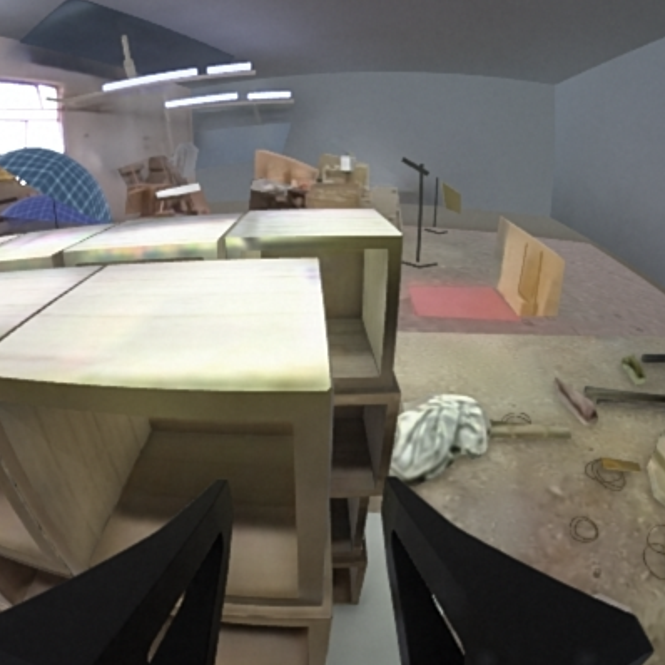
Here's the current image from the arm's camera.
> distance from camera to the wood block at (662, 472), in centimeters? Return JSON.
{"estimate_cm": 44.3}
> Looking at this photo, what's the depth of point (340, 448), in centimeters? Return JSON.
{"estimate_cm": 29.2}
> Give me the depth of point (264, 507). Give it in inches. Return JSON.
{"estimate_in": 5.4}
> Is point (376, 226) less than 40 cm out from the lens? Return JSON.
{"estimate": true}
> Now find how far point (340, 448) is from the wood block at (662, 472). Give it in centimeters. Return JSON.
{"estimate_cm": 53.7}
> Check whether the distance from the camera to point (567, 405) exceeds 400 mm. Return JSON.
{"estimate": true}
